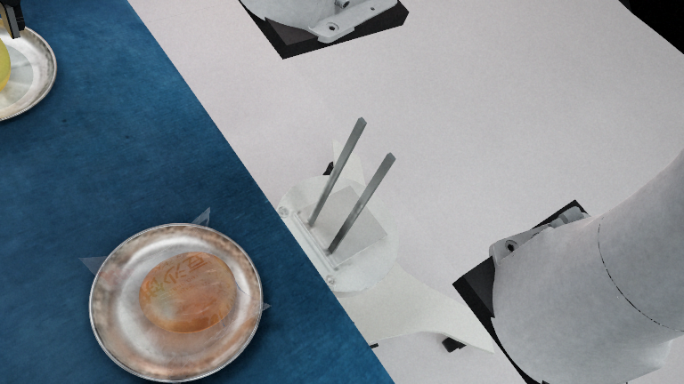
> Judge whether point <583, 315> lies more than 60 cm away from the camera. (yes/no)
no
> Depth reading at point <592, 356>?
45.5 cm
> Looking at this photo, what's the depth of the wrapped pastry at pixel <187, 309>?
41.1 cm
> In this picture, how far from the camera is point <106, 116>?
53.0 cm
